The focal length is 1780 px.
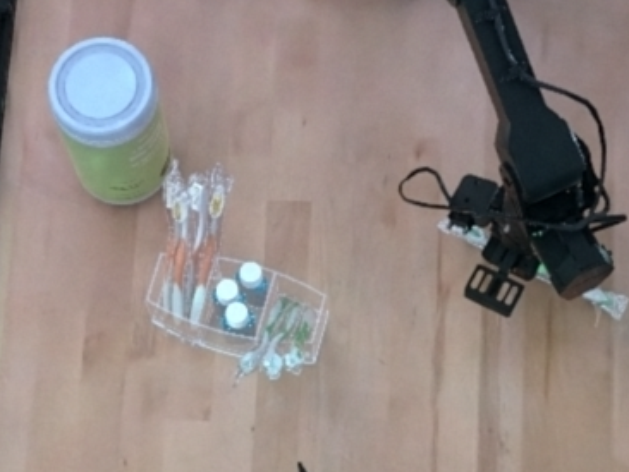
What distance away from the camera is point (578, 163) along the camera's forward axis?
64.48 inches

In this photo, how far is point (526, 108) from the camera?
163.0 centimetres

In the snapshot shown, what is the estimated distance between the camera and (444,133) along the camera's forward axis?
1961mm

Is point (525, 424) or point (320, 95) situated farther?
point (320, 95)

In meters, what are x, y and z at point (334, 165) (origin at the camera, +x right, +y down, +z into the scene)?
(0.022, -0.077, 1.950)

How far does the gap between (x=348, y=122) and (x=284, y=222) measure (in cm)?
13.6

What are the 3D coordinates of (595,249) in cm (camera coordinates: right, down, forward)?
(26.2, 1.3, 166.4)

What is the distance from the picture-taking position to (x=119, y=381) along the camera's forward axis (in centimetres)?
187.3

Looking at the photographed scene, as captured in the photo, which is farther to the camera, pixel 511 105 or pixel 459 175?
pixel 459 175

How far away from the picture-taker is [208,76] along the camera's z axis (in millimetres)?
1987

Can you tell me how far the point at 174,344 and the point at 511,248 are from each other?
37.3 centimetres

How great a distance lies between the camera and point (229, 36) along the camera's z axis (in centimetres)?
200.3

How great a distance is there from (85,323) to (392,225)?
1.142 ft

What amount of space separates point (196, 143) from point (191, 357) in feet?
0.81

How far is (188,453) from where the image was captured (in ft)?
6.06

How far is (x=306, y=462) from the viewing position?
184.2 cm

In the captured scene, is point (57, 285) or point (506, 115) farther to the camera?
point (57, 285)
